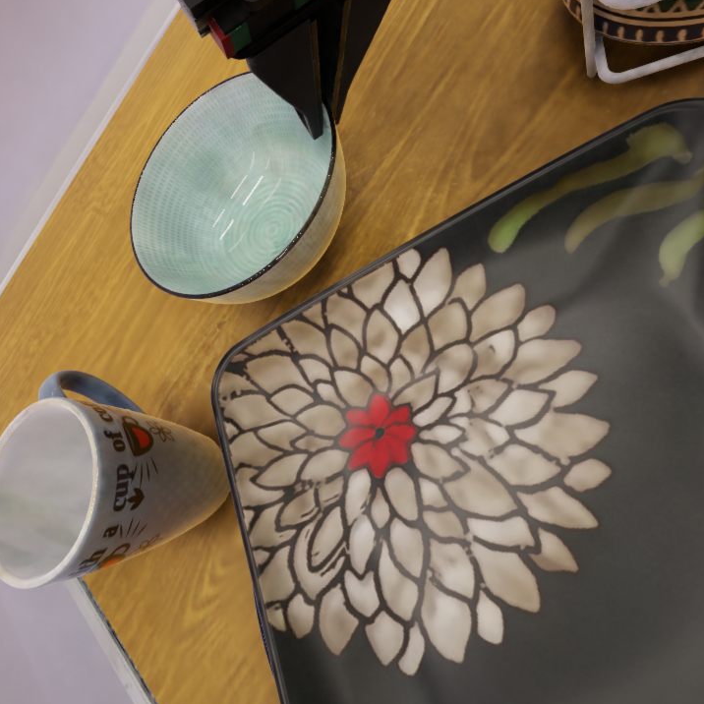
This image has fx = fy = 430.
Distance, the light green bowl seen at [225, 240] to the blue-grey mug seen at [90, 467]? 13.7 cm
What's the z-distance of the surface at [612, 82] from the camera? 18.6 cm
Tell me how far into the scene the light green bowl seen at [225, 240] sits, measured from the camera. 23.9 cm
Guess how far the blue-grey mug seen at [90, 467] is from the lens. 20.9 cm
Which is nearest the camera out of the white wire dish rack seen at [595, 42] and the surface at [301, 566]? the surface at [301, 566]
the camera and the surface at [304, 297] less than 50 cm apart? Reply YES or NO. YES
